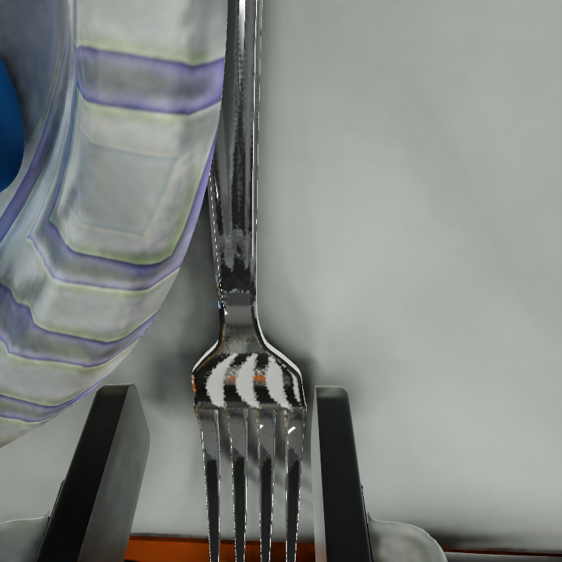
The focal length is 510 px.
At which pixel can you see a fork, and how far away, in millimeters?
[267,372], 101 millimeters

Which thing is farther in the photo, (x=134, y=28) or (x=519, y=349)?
(x=519, y=349)

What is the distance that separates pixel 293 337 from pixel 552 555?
0.11 m

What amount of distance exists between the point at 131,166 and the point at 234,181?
0.03 meters

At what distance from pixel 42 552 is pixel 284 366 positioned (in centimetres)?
4.9

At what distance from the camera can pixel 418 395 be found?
115 millimetres

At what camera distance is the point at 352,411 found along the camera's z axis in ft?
0.39

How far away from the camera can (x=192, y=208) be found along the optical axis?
0.05m

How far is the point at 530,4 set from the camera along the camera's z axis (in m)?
0.07

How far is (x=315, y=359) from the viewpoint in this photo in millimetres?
110

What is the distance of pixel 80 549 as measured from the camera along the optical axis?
0.07 m

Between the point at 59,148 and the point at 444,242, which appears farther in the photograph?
the point at 444,242

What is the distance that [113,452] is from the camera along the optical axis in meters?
0.09

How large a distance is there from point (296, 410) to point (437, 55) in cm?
7.5

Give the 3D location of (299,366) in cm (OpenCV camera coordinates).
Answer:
(0.4, 1.8, 11.1)

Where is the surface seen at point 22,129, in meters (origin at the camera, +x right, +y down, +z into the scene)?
(-0.038, -0.022, 0.074)

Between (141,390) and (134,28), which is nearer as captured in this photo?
(134,28)

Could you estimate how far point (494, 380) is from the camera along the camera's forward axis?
0.367 feet
